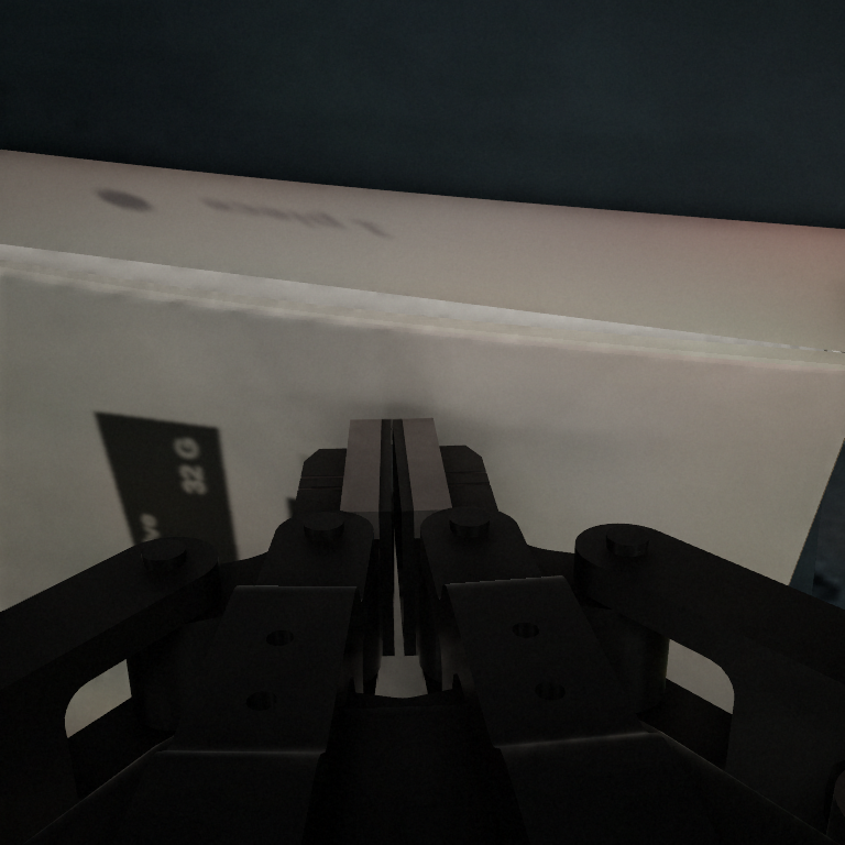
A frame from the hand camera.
does the gripper's pointing line pass within 1.1 inches of the spot at column 216, row 272
[a] Yes [b] No
b

For alignment with the spot at column 202, row 347, is a rightward move of the end effector required?
[a] Yes [b] No
b

What's the left/right, up/down, in/out move that gets the jaws onto the spot at column 352, row 414 (inches)?
0.3 inches to the left; 0.3 inches up; 0.6 inches forward

